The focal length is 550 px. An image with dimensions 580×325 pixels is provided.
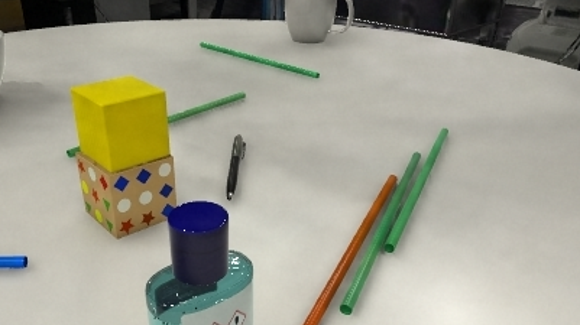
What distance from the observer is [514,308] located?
0.35 metres

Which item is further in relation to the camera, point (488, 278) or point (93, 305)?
point (488, 278)

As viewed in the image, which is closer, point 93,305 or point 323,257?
point 93,305

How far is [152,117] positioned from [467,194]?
0.28 m

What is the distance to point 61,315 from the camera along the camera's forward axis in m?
0.32

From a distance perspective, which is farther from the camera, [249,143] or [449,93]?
[449,93]

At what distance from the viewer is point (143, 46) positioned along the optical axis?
92.3cm

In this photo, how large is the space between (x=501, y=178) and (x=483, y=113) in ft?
0.59

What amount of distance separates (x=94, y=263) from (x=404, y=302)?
212 millimetres

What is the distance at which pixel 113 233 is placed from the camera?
0.40 meters

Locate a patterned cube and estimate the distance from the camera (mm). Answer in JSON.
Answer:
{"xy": [113, 200], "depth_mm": 385}

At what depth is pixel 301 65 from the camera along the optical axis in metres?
0.84

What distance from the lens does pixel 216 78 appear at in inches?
30.42

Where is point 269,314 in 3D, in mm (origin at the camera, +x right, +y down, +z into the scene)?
(-13, 94, 333)

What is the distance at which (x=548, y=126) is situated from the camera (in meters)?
0.64

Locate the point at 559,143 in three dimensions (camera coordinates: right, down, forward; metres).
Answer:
(0.284, -0.019, 0.598)

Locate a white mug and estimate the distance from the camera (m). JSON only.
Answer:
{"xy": [310, 16], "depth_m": 0.938}

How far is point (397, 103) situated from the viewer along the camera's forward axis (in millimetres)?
701

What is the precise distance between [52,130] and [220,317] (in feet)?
1.44
